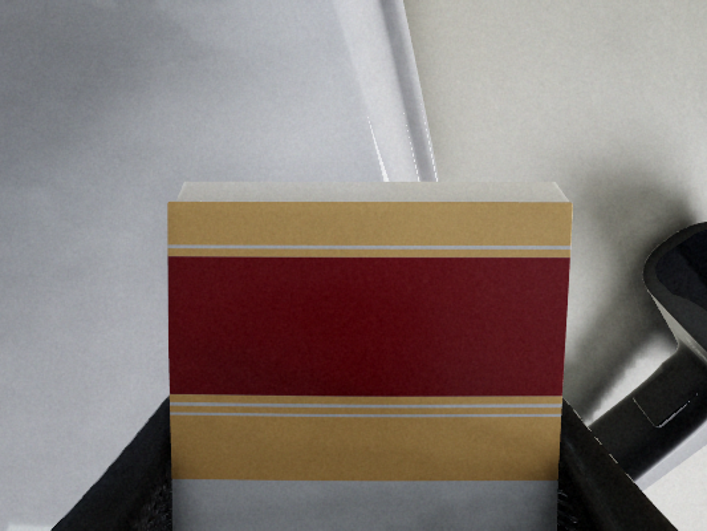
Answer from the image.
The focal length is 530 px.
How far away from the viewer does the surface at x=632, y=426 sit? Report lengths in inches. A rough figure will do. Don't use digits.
Nine inches.
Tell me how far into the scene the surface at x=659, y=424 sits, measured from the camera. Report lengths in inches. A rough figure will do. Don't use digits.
Nine inches.
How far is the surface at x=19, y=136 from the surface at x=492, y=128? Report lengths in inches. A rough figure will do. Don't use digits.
Five inches.
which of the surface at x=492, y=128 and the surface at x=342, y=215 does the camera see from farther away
The surface at x=492, y=128.
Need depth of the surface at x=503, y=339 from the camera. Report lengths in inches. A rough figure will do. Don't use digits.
Three inches.
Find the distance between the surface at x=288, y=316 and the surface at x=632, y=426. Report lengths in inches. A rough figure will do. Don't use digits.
Eight inches.
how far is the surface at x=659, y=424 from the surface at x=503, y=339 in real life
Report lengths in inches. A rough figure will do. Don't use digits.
Seven inches.
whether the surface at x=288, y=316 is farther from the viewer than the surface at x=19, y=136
No.
